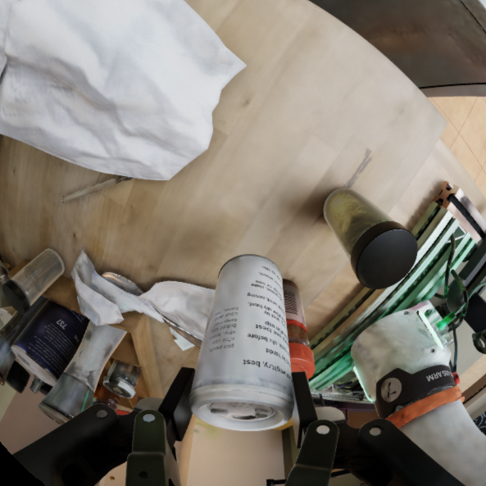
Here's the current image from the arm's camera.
Tell me whether the clear container seen at (x=350, y=216) is left or right of the end effector. Tell me briefly. I'd say right.
Which way is the clear jar seen at (x=24, y=292) from the fingertips, left or right, and how far? Measure in mm. Tell me briefly. Something like 295 millimeters left.
Looking down from my wrist, is the small white cloth seen at (x=188, y=299) off to my left? (yes/no) Yes
The clear container seen at (x=350, y=216) - up or down from the gripper axis in the wrist image? Tell me briefly. Looks like up.
